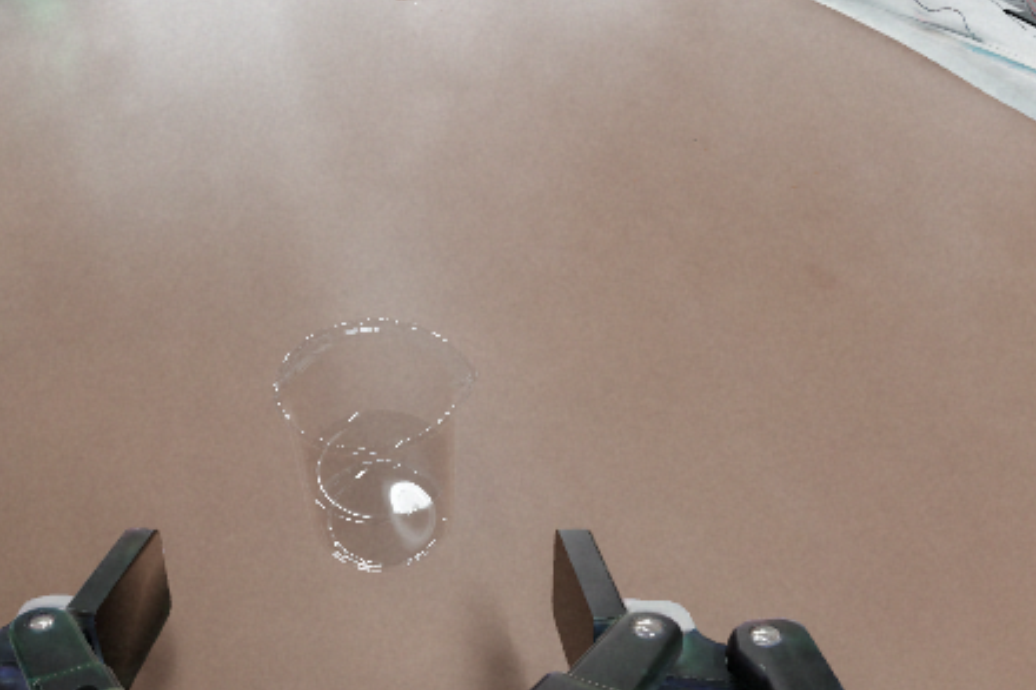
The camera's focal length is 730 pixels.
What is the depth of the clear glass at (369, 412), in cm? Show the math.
Physical size ≈ 7.1 cm
Opposite edges: (344, 565), (386, 318)
Size in pixels = √((386 - 344)² + (565 - 318)²) = 251 px
Depth = focal length · physical size / size in pixels = 730 · 7.1 / 251 = 20.6 cm
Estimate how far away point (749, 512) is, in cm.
21.3
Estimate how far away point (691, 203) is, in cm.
35.9
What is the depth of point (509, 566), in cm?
20.5
